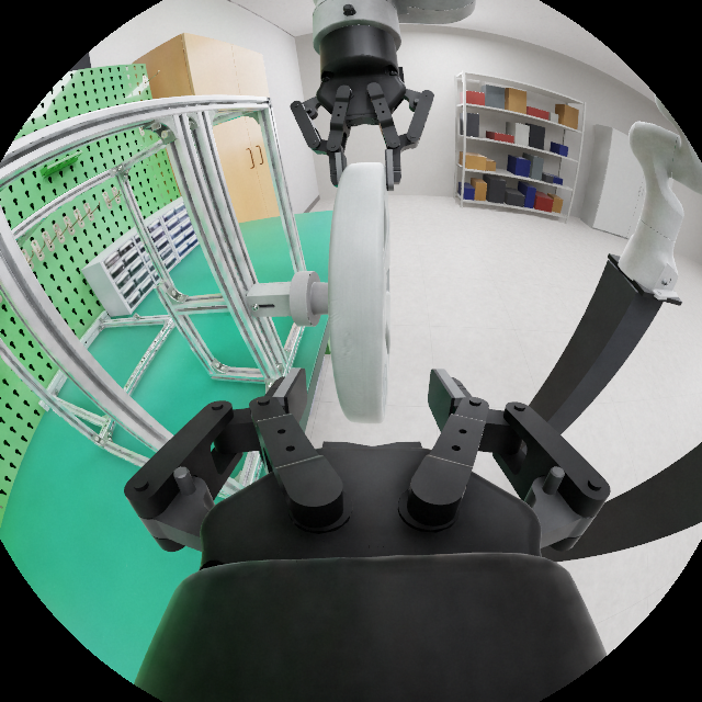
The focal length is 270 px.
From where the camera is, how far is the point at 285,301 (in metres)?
0.316

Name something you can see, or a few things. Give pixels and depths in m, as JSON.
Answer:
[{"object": "gray wheel", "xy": [358, 299], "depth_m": 0.170}]

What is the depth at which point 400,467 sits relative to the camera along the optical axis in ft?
0.228

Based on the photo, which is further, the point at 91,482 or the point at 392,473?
the point at 91,482

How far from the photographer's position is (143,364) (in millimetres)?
515

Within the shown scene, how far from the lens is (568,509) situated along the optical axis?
0.166ft

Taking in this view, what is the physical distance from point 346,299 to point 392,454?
115 mm

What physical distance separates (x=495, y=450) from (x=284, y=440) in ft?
0.270

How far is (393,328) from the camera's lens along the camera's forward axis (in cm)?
172.4

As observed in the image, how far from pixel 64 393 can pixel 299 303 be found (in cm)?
87.1

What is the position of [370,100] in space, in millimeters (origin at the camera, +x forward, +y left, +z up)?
(172, -17, 223)

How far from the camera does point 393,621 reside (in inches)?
0.57

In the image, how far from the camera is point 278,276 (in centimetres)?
72.0

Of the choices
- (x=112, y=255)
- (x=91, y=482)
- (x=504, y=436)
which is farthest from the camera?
(x=112, y=255)

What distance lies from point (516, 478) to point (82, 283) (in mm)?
1157

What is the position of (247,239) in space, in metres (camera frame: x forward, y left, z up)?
(0.963, 0.406, 0.437)

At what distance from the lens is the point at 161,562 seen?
0.252 metres

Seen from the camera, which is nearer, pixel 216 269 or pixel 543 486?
pixel 543 486
